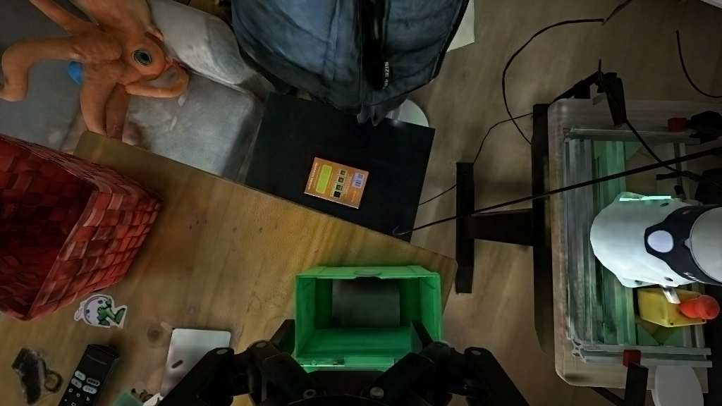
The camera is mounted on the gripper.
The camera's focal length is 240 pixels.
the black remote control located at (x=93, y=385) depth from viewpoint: 10.8 inches
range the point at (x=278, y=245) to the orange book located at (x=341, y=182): 21.8 inches
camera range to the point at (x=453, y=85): 50.5 inches
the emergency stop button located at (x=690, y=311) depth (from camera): 17.6 inches
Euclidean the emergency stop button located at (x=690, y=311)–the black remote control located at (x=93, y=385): 36.2 inches
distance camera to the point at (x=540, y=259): 23.7 inches
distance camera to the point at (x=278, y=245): 11.8 inches
